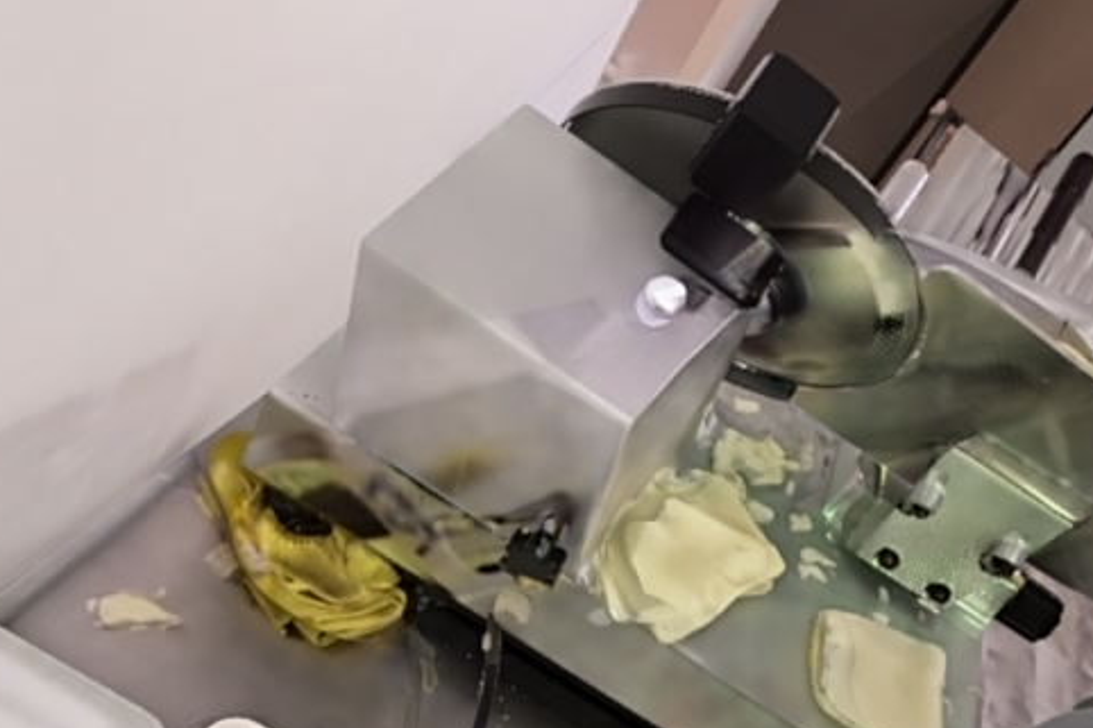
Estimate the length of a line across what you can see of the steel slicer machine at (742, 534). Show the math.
True span ≈ 36.5 cm
Opposite edges: (600, 689), (977, 281)
Apparent span = √((977 − 600)² + (689 − 281)²) = 556 px
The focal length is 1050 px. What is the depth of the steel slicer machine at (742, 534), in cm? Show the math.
Distance = focal length × true span ÷ apparent span = 1050 × 36.5 ÷ 556 = 68.9 cm
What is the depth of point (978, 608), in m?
0.876
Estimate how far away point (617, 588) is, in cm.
69.3
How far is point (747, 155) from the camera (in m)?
0.579
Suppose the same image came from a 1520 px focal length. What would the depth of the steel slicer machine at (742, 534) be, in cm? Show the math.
Distance = focal length × true span ÷ apparent span = 1520 × 36.5 ÷ 556 = 99.8 cm
